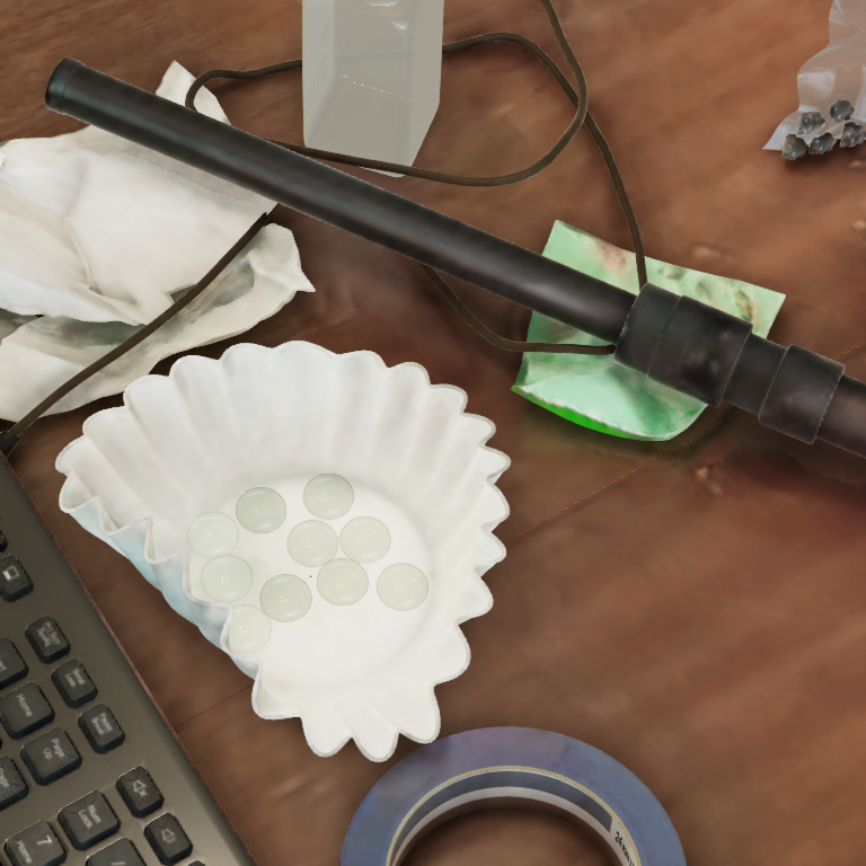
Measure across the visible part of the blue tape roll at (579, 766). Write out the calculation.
Actual span: about 9.1 cm
Opposite edges: (366, 796), (654, 796)
Span in pixels = 654 - 366 = 288 px
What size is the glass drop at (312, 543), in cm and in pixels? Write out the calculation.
Actual span: about 1.8 cm
Opposite edges: (286, 543), (337, 543)
Span in pixels = 337 - 286 = 51 px
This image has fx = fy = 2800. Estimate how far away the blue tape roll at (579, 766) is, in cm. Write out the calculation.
Depth = focal length * actual span / span in pixels = 2800 * 9.1 / 288 = 88.5 cm
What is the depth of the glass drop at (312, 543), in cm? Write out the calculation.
Depth = focal length * actual span / span in pixels = 2800 * 1.8 / 51 = 98.8 cm
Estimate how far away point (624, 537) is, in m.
0.975
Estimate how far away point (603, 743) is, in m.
0.930
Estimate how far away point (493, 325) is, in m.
1.024
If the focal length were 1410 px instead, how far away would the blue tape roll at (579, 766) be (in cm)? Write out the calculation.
Depth = focal length * actual span / span in pixels = 1410 * 9.1 / 288 = 44.6 cm
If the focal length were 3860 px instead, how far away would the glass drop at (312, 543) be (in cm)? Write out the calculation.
Depth = focal length * actual span / span in pixels = 3860 * 1.8 / 51 = 136.2 cm
